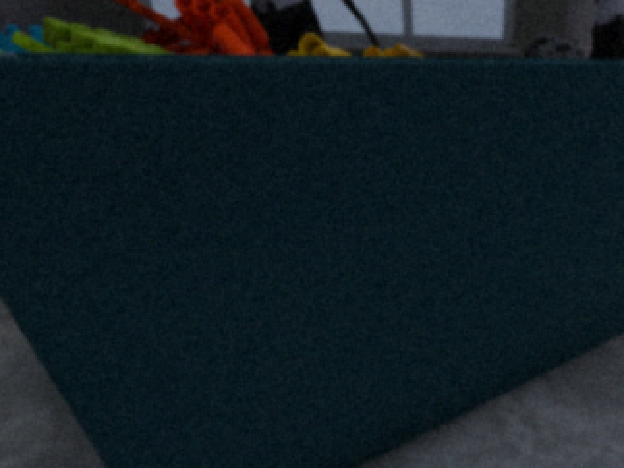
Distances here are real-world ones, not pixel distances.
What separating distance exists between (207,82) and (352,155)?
26 millimetres

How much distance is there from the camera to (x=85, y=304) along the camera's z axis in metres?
0.088

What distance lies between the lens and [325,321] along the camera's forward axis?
10.2 centimetres

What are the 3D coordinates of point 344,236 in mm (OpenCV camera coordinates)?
(9, 1, 98)

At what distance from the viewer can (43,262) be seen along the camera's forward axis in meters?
0.085

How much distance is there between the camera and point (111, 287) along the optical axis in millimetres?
88

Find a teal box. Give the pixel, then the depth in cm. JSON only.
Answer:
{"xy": [505, 231], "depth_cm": 11.2}

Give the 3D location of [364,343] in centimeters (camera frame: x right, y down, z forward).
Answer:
(1.4, 2.7, 10.7)

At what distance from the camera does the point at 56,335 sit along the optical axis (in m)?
0.088

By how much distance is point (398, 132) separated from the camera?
0.314 feet

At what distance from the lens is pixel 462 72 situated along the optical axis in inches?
3.80

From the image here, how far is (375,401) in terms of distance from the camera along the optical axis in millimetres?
113
